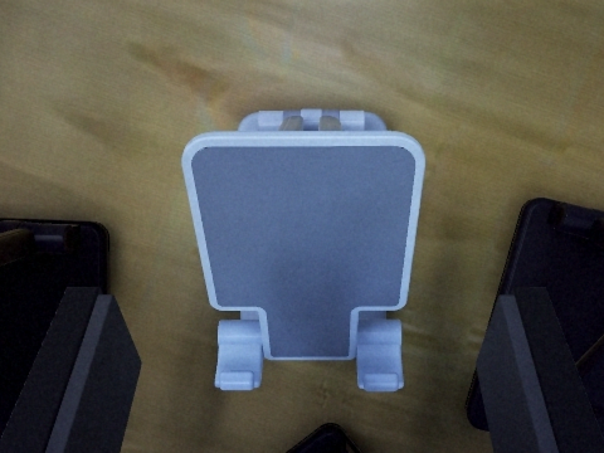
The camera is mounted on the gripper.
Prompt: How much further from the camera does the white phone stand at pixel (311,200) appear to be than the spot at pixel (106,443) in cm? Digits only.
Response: 4.6

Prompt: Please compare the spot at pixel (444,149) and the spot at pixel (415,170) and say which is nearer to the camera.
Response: spot at pixel (415,170)

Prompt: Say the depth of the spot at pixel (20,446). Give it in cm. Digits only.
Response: 9.9

